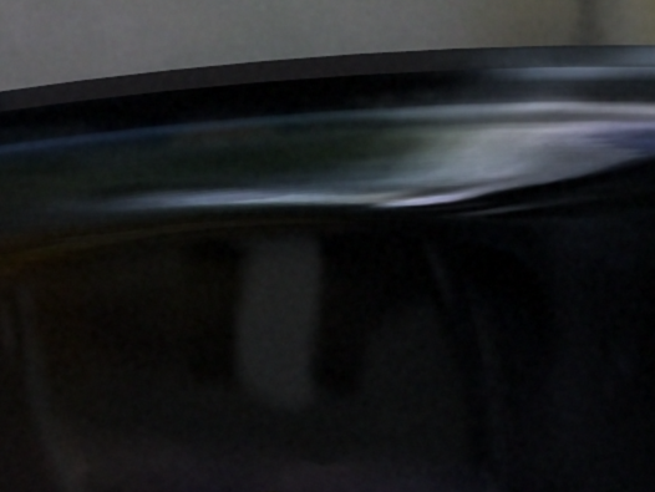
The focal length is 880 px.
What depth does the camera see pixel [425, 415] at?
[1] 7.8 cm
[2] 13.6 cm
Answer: 2
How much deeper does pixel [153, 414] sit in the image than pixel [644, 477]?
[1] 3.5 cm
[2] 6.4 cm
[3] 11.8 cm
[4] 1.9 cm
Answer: 1
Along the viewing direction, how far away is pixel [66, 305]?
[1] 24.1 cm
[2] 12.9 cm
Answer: 2
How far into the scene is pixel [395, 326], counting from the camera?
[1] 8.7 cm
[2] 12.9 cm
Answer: 2
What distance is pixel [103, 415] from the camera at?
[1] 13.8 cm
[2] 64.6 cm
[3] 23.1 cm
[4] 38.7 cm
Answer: 1
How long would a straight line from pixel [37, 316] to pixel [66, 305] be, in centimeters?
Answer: 0.5 cm.
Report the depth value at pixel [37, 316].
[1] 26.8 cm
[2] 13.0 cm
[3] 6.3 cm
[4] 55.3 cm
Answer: 2
